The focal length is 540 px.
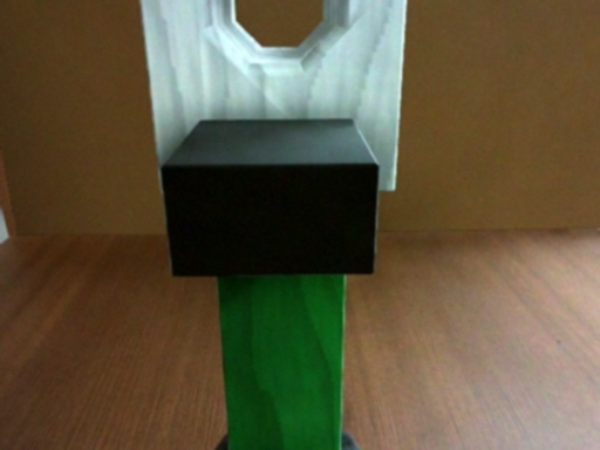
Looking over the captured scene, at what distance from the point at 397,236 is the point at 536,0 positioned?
0.323 meters

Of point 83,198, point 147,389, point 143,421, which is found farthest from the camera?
point 83,198

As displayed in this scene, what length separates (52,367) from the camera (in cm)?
46.0

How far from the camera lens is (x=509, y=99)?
26.02 inches

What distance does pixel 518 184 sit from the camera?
70.7 centimetres

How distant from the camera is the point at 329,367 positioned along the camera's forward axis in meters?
0.063

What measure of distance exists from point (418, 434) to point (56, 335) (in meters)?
0.338

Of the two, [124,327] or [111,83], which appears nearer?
[124,327]

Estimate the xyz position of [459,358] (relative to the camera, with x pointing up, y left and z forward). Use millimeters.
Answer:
(-115, -139, 467)

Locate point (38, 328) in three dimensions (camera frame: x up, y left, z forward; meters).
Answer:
(-0.099, 0.251, 0.516)

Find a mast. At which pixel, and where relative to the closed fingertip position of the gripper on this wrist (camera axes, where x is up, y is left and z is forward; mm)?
[259, 184], offset (44, 1, -59)

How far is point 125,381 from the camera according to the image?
0.441 metres

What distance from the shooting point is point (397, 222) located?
72.5 cm

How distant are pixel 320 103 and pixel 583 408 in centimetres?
44.3

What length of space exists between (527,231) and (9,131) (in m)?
0.685

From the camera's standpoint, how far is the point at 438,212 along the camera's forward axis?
0.720m

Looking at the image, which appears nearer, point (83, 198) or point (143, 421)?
point (143, 421)

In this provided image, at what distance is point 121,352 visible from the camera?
0.479 meters
